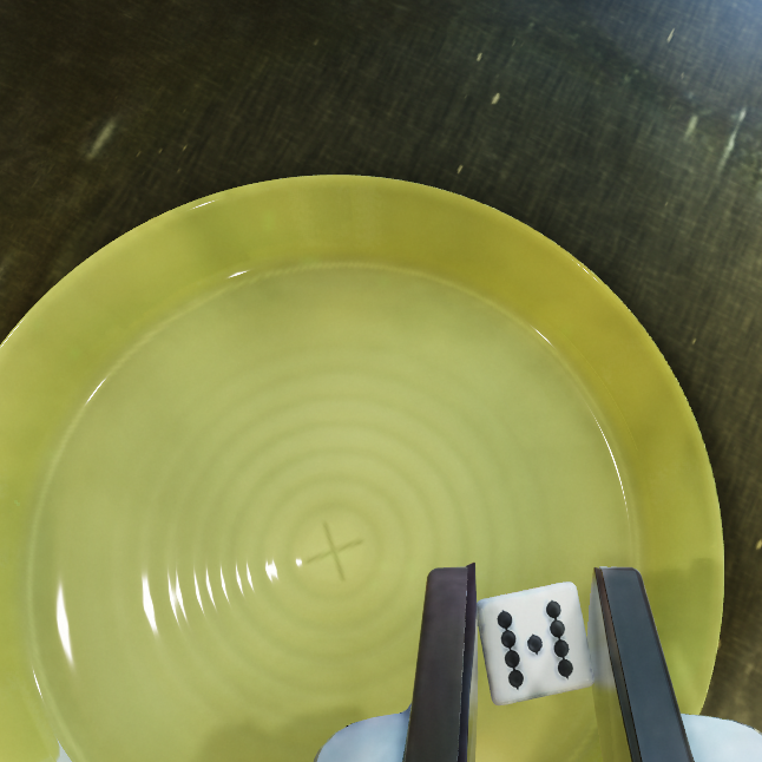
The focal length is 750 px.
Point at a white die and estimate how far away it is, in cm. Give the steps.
Location: (543, 642)
Edge pixels: (523, 591), (544, 695)
Size in pixels = sqrt((544 - 523)**2 + (695 - 591)**2) = 106 px
Real size ~ 1.6 cm
Depth = focal length * real size / size in pixels = 750 * 1.6 / 106 = 11.3 cm
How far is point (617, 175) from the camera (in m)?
0.21
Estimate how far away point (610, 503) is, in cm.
19.1
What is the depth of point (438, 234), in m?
0.20
